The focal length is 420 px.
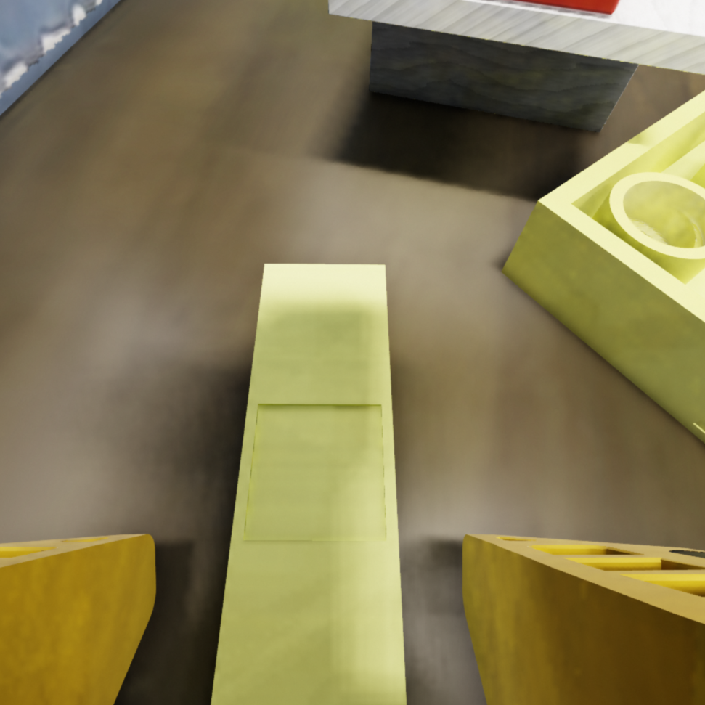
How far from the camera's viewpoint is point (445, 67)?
0.172m

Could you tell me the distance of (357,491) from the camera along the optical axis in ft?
0.262

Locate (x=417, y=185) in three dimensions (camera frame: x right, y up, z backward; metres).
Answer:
(0.025, 0.064, -0.161)

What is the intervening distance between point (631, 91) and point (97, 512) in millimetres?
262

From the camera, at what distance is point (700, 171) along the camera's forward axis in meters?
0.142

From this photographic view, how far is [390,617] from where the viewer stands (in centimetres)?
7.0

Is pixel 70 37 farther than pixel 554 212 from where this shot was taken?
Yes

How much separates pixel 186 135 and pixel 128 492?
14.1 centimetres

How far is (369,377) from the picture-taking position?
0.296 feet

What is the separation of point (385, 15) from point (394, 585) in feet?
0.448

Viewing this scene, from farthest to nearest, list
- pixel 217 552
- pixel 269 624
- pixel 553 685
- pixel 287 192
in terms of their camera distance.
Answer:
pixel 287 192, pixel 217 552, pixel 269 624, pixel 553 685

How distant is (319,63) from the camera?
19.9 cm

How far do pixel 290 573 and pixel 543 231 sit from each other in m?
0.107

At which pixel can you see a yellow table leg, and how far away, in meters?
(329, 477), 0.081 meters

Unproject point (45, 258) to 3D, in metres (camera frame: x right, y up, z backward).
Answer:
(-0.103, 0.031, -0.141)

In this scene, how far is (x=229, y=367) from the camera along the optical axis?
4.87 inches

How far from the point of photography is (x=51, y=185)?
0.517 ft

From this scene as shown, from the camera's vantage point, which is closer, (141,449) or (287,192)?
(141,449)
